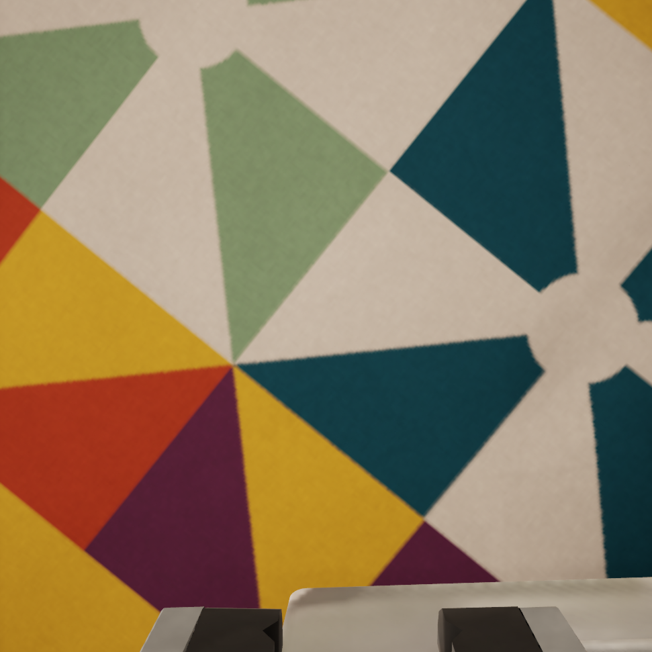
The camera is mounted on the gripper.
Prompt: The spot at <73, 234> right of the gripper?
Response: Nope

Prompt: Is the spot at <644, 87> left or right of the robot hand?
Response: Looks like right.

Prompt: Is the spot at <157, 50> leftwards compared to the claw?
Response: Yep

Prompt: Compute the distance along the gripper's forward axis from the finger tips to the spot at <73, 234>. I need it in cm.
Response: The spot at <73, 234>: 18 centimeters.

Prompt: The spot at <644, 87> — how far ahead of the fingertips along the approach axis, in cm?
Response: Roughly 17 centimeters.

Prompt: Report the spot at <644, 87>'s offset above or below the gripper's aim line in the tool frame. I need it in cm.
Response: Move the gripper 12 centimeters up.

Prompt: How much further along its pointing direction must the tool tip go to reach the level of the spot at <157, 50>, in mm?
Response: 180 millimeters from the fingertips.

